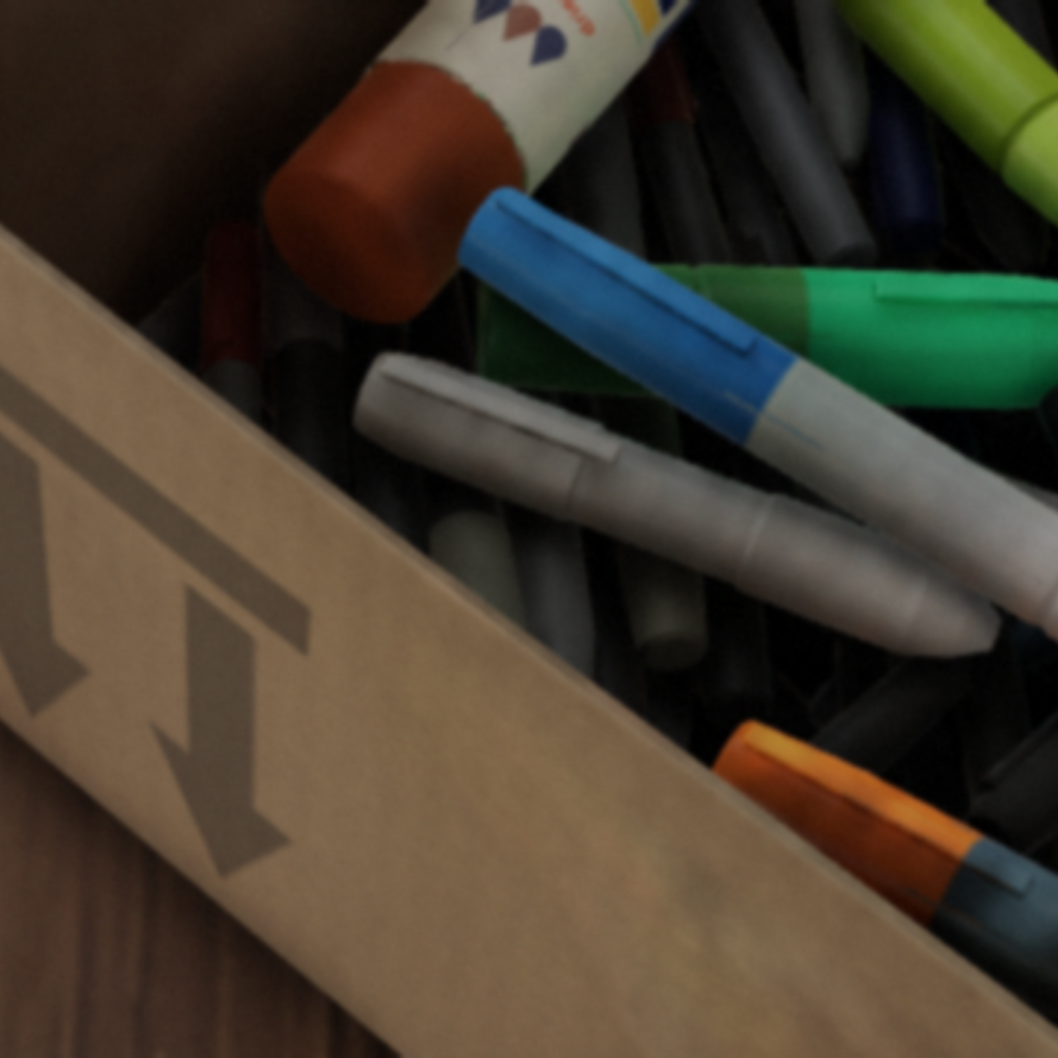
Based on the photo, the length of the grey pen near (577, 468) is estimated at 0.082 m.
The grey pen near (577, 468) measures 0.011 m across.
The lime highlighter near (1012, 124) has a depth from the camera of 0.433 m.
The Euclidean distance from the lime highlighter near (1012, 124) to the grey pen near (577, 468) measures 0.084 m.
